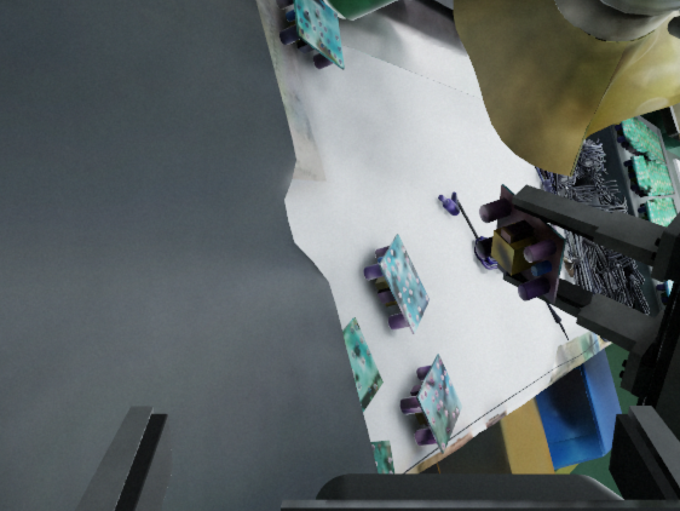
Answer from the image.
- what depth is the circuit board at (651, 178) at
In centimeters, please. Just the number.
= 129.7
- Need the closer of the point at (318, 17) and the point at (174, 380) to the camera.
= point at (174, 380)
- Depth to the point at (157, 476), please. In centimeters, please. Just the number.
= 14.3
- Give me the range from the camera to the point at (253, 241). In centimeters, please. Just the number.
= 33.0
